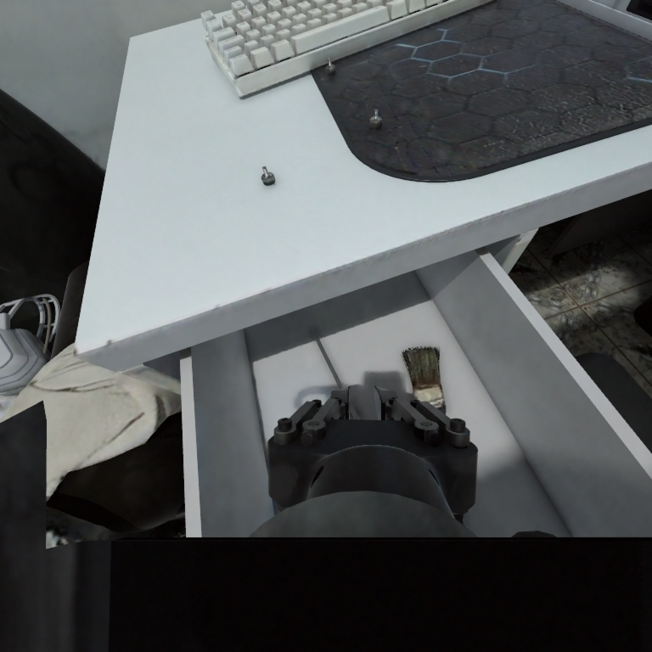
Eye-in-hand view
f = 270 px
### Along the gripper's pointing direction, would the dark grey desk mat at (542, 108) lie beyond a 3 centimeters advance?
No.

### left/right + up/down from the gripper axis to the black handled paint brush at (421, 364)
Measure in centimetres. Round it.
Right: 8 centimeters and up: 0 centimeters.

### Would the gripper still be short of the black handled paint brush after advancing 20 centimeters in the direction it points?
No.

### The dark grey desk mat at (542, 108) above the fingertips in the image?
Yes.

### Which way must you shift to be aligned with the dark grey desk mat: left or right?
Right.

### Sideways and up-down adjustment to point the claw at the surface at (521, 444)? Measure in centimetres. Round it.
Right: 17 centimeters and down: 7 centimeters.

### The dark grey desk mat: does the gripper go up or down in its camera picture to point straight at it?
Up.

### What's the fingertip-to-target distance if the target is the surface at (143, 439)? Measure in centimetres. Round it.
~33 centimeters.

